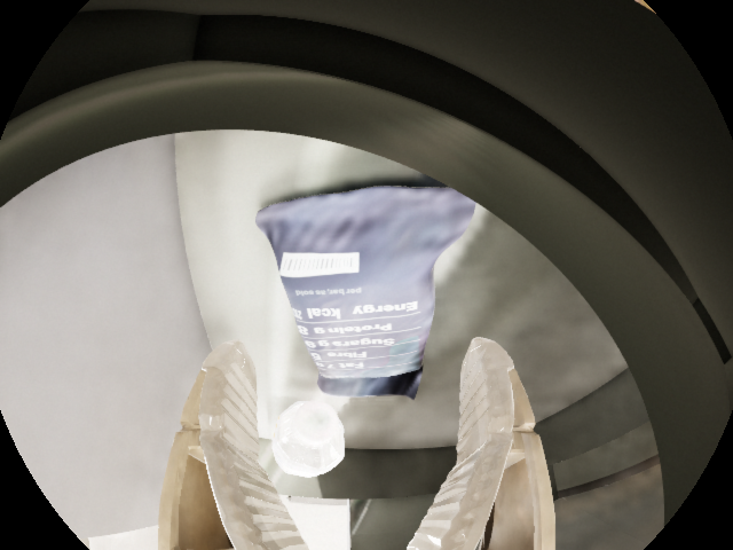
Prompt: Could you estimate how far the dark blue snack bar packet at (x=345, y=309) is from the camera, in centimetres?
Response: About 9.7 centimetres from the camera.

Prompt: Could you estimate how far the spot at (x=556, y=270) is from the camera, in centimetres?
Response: About 11.0 centimetres from the camera.

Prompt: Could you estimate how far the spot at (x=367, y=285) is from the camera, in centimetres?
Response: About 8.9 centimetres from the camera.

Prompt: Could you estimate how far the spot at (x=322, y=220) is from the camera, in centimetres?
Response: About 8.1 centimetres from the camera.

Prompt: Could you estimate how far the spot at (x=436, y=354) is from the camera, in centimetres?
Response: About 15.9 centimetres from the camera.

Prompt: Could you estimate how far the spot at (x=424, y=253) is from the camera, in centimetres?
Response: About 8.5 centimetres from the camera.

